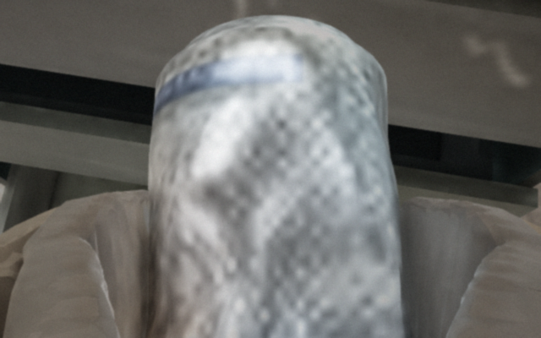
Which object, the surface at (399,55) or the surface at (510,193), has more distance to the camera?
a) the surface at (399,55)
b) the surface at (510,193)
b

I'd like the distance from the camera to the surface at (73,38).
a) 16.9 centimeters
b) 30.2 centimeters
b

How far is the surface at (305,276) from where the picture was taken?
a) 2.7 centimeters
b) 4.0 centimeters
c) 9.4 centimeters
d) 6.2 centimeters
c

which is deeper the surface at (411,14) or the surface at (105,205)
a) the surface at (411,14)
b) the surface at (105,205)
a

Based on this photo, what's the distance between the surface at (305,276) and the surface at (510,193)?
a) 20.4 centimeters
b) 39.7 centimeters
b

How far away from the viewer does the surface at (46,3) sit?
a) 27.3 centimeters
b) 55.1 centimeters
c) 110.9 centimeters
a

The surface at (73,38) to the surface at (105,205), how far?
a) 17.3 centimeters
b) 24.4 centimeters
c) 12.3 centimeters
b

